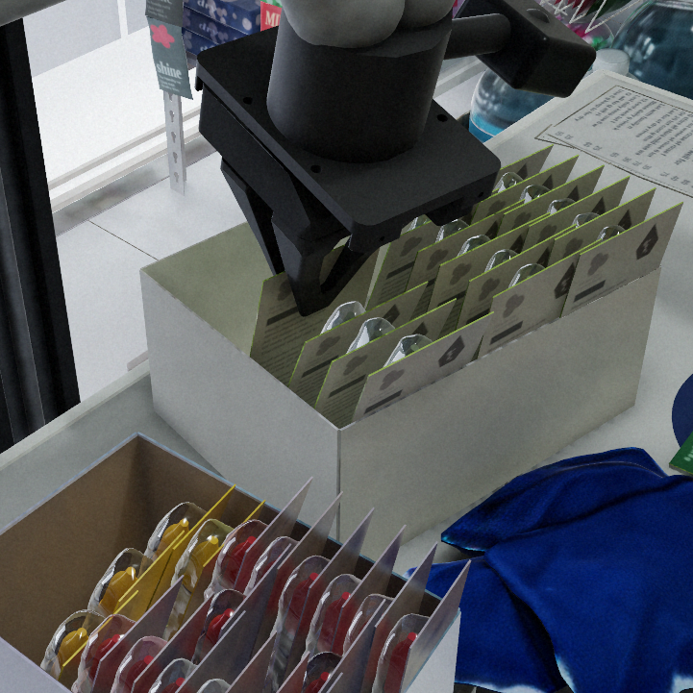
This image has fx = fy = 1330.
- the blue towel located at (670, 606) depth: 0.49 meters
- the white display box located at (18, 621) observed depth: 0.48 meters
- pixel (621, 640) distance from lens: 0.47 meters
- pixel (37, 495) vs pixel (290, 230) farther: Pixel (37, 495)
